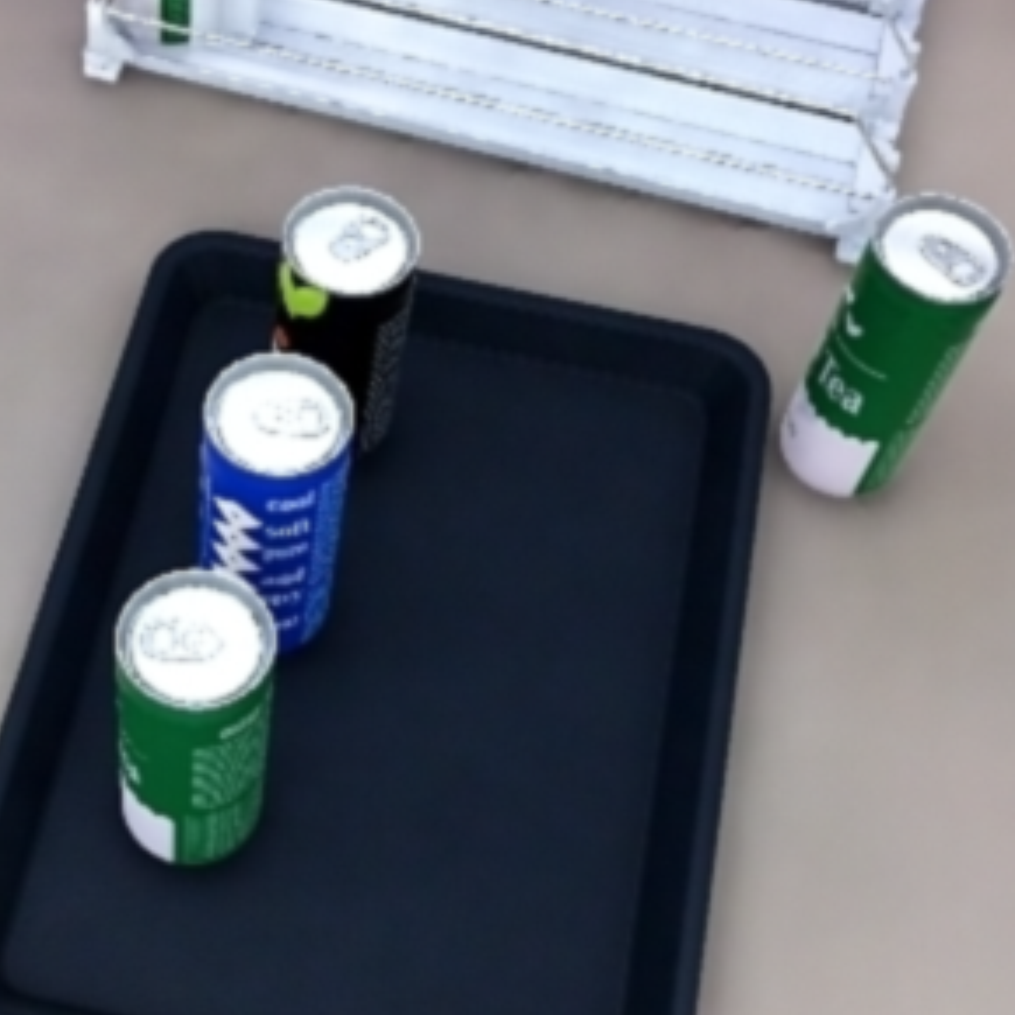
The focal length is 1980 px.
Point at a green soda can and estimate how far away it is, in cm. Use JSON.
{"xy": [932, 292], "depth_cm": 73.5}
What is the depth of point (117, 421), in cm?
82.4
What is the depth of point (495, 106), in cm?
89.8
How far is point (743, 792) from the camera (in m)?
0.778
